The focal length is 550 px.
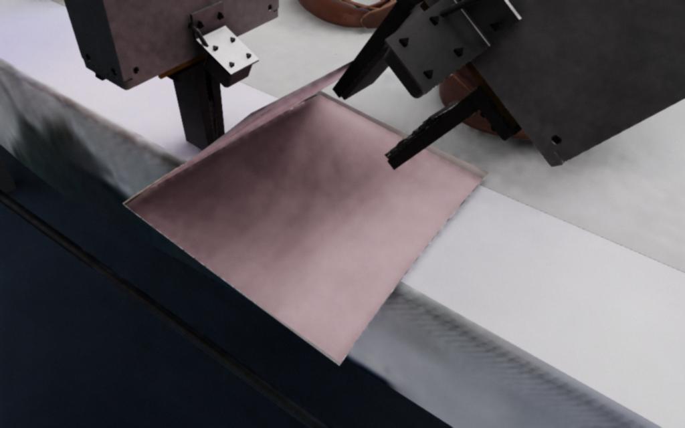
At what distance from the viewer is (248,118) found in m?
0.26

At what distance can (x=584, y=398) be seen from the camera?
12.61 inches

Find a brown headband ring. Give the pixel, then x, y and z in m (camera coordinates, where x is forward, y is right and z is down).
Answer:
(318, 9), at (0.626, -0.027, -0.232)

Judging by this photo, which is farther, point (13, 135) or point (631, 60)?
point (13, 135)

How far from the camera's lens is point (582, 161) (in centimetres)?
46.9

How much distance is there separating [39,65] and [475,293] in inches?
18.26

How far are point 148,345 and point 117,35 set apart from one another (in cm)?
95.7

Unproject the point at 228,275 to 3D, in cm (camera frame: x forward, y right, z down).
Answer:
(36.5, -7.5, 4.1)

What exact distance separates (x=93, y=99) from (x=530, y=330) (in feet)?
1.37

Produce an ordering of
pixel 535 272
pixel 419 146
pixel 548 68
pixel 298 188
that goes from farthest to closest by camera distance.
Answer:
pixel 298 188 → pixel 535 272 → pixel 419 146 → pixel 548 68

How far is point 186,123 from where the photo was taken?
1.460 ft

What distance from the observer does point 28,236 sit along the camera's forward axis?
1.35 meters

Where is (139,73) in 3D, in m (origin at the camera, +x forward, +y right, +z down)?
(0.348, -0.128, -0.089)

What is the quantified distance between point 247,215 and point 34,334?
98.8cm

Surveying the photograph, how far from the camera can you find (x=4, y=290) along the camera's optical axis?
4.064ft

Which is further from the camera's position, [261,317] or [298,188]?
[261,317]

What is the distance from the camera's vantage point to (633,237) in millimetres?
408

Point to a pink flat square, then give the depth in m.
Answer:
(305, 164), 0.449 m

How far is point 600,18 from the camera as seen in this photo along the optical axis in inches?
7.59
